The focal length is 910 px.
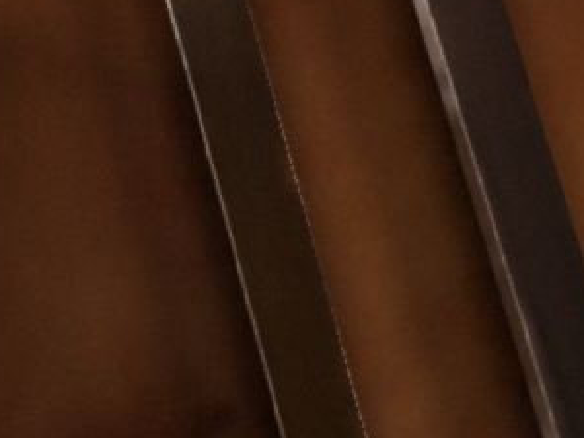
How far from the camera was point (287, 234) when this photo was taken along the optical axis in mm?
287

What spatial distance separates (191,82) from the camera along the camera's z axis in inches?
11.29

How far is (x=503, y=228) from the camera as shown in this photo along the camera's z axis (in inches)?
11.54

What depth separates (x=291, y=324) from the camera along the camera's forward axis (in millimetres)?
286

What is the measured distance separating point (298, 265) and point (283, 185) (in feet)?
0.084

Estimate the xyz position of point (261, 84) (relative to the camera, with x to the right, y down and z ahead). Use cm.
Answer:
(-1.0, -4.3, 28.9)

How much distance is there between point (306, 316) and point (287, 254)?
0.020m

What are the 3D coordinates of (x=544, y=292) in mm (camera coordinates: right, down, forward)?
(79, 23, 293)

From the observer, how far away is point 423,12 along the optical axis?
0.300 meters

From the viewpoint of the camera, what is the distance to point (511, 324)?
0.996 ft

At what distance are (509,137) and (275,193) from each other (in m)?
0.077

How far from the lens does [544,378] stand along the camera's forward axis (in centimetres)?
29.2

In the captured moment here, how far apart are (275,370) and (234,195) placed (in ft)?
0.183

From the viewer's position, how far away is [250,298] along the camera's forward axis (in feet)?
0.935
